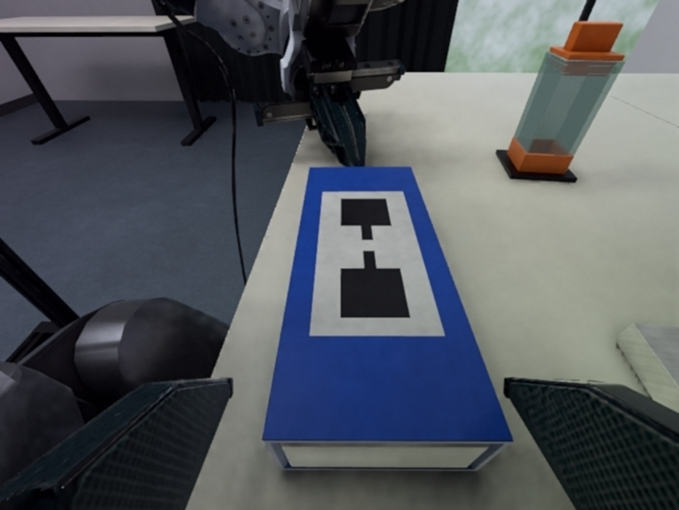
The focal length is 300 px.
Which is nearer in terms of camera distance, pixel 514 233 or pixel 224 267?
pixel 514 233

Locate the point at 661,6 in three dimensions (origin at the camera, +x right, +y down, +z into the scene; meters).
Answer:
(0.789, -0.607, 0.727)

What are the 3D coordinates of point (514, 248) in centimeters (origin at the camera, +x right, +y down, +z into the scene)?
(10.2, -0.4, 17.4)

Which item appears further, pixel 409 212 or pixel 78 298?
pixel 78 298

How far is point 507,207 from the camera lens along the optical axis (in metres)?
0.20

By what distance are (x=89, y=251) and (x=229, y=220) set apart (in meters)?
0.65

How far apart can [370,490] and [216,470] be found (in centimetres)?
5.0

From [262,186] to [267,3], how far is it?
1.67 meters

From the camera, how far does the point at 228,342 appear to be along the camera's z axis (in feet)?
0.43

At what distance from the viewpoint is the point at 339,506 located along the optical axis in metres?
0.09

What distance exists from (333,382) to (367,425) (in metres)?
0.01

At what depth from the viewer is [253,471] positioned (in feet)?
0.31

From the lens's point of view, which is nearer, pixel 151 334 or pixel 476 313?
pixel 476 313

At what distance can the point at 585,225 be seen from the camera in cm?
19.0

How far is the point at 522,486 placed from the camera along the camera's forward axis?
0.302 feet

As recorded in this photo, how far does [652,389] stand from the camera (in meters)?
0.11

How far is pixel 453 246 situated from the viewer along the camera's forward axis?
175mm
